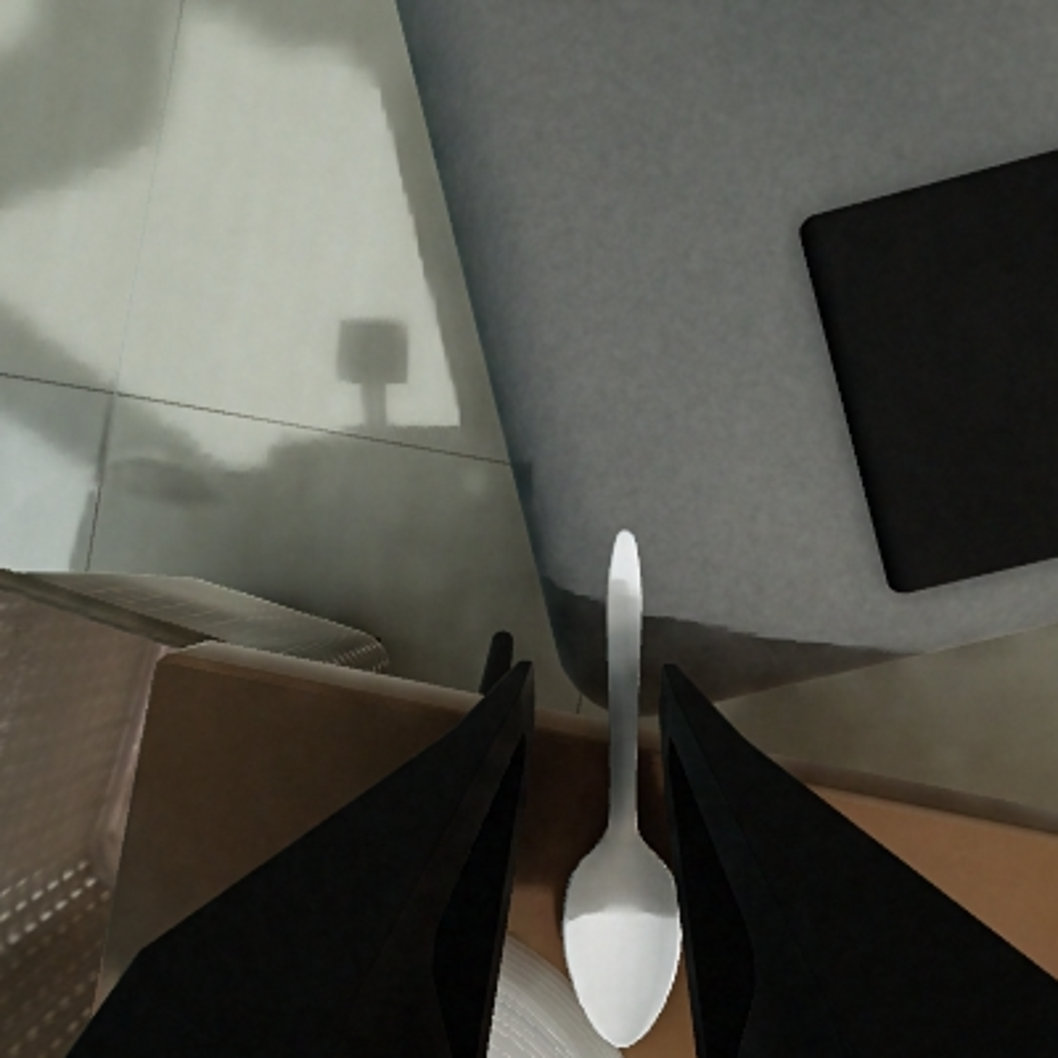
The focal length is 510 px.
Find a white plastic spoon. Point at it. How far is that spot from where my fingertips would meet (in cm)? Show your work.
Where the fingertips would meet: pixel (597, 687), depth ≈ 11.3 cm
White plastic spoon: pixel (625, 969), depth ≈ 11.2 cm
Ahead = object depth - fingertip depth = 11.2 - 11.3 = -0.1 cm
Right of the fingertips ≈ 0.6 cm
Down from the fingertips ≈ 6.2 cm
Straight-line distance = √(ahead² + right² + down²) = √((-0.1)² + 0.6² + 6.2²) = 6.2 cm
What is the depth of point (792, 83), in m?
0.200
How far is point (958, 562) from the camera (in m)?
0.191
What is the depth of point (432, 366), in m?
0.401
